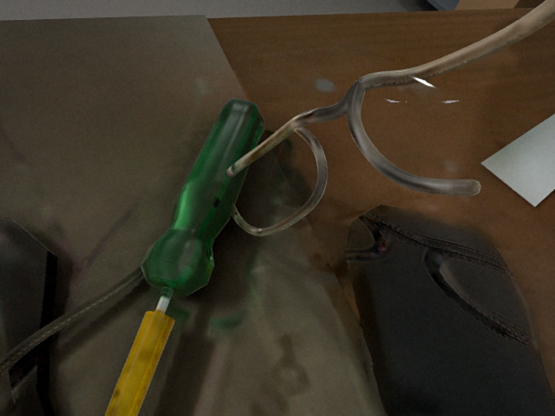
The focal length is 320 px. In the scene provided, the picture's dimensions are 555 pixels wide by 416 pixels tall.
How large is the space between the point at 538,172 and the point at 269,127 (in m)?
0.181

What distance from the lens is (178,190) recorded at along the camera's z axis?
0.534ft

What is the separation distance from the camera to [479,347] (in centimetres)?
13.1

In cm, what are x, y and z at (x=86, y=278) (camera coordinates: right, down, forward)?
(-7.8, 2.9, 13.2)

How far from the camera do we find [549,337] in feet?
0.496

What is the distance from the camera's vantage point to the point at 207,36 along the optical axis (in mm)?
246

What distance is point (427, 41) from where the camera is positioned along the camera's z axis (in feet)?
0.999

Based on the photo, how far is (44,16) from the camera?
148.8 cm

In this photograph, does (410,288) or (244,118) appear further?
(244,118)

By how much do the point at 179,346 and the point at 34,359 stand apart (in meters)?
0.047

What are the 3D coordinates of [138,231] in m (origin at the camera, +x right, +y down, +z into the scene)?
(-0.063, 0.011, 0.147)

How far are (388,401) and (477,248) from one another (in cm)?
9.4

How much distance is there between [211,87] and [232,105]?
0.191ft

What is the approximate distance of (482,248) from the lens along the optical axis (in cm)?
16.5

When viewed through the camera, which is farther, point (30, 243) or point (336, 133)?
point (336, 133)

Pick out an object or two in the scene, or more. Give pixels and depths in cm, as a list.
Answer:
- green handled screwdriver (204,210): 12.9 cm
- eyeglasses (491,119): 7.2 cm

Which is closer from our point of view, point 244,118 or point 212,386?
point 212,386

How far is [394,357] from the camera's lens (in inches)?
4.63
